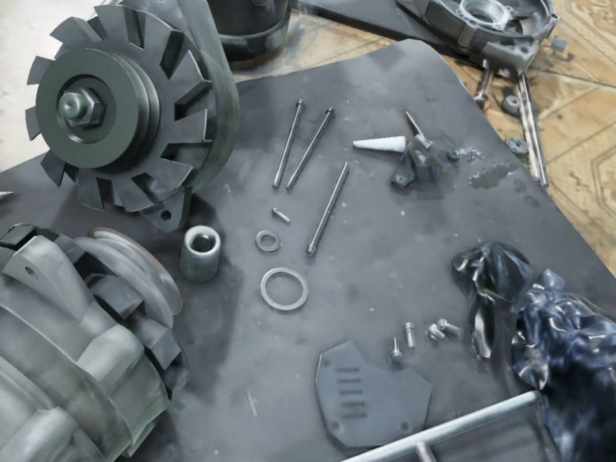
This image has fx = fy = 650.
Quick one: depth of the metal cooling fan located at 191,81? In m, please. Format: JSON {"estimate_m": 0.416}
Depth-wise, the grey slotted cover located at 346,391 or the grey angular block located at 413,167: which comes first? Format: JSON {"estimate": "grey slotted cover"}
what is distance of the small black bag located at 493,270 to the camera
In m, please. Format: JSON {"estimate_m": 0.514}
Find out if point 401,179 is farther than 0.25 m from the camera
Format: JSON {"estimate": true}
